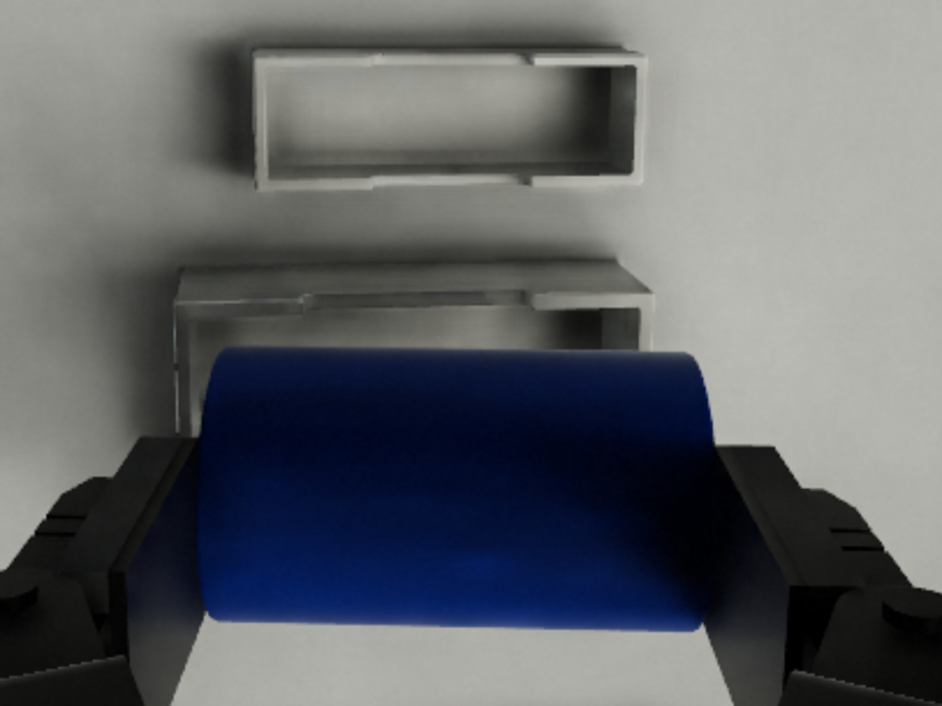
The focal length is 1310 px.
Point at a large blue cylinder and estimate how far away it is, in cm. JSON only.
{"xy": [565, 487], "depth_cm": 14.4}
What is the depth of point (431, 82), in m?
0.192
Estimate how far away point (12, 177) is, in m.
0.189
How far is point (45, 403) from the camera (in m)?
0.196
